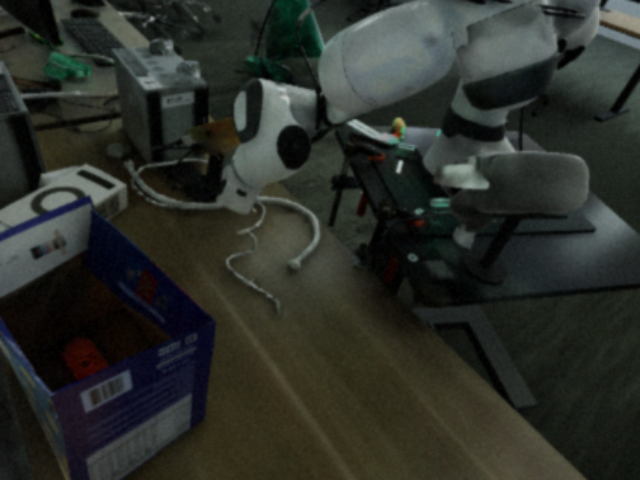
The distance from the camera to the spot at pixel column 107, row 169 is 977mm.
Seen from the camera, the spot at pixel column 532, row 304 lies at a depth of 1908mm.
Of the spot at pixel column 560, row 181 and the open cardboard box at pixel column 92, row 438, the lower depth value goes to the open cardboard box at pixel column 92, row 438.
The spot at pixel column 283, row 88 is at a depth of 717mm.
The open cardboard box at pixel column 92, row 438 and the spot at pixel column 566, row 222 are 964mm apart.
The spot at pixel column 532, row 304 lies at a distance from the spot at pixel column 107, row 169 of about 1752mm.
